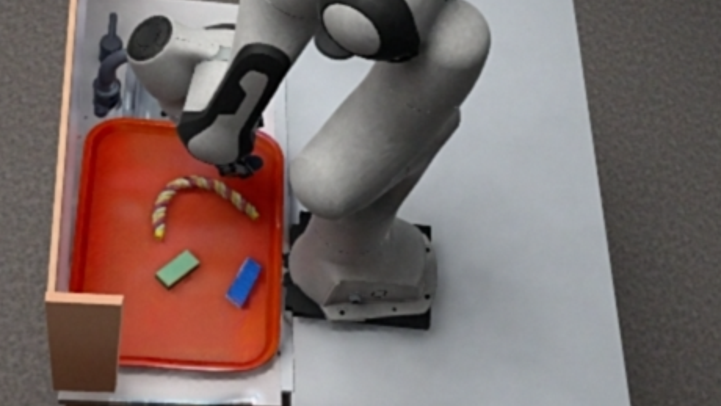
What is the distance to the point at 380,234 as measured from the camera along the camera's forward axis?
66.66 inches

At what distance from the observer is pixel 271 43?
141.9cm

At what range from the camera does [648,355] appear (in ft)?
9.063

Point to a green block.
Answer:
[185,261]

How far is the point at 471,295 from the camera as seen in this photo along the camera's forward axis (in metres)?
1.913

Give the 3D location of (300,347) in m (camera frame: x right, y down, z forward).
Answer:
(-0.088, 0.210, 1.820)

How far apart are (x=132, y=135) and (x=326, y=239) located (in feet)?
1.343

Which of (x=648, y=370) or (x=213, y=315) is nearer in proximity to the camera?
(x=213, y=315)

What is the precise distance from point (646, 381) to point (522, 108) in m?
0.898

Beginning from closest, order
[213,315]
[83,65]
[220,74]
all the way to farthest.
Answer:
[220,74] < [213,315] < [83,65]

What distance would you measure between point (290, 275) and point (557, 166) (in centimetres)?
51.3

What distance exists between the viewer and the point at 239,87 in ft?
4.813

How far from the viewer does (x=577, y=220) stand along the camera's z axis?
2.020m

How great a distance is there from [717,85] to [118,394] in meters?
2.022

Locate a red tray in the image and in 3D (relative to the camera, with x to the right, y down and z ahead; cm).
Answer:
(124, 262), at (-34.2, 8.6, 182.6)

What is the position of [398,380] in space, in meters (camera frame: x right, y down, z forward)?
(0.056, 0.259, 1.820)

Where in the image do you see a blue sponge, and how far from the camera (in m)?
(239, 297), 1.814 m

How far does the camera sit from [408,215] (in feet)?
6.453

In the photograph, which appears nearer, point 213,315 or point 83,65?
point 213,315

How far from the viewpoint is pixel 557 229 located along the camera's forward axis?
2.003 meters
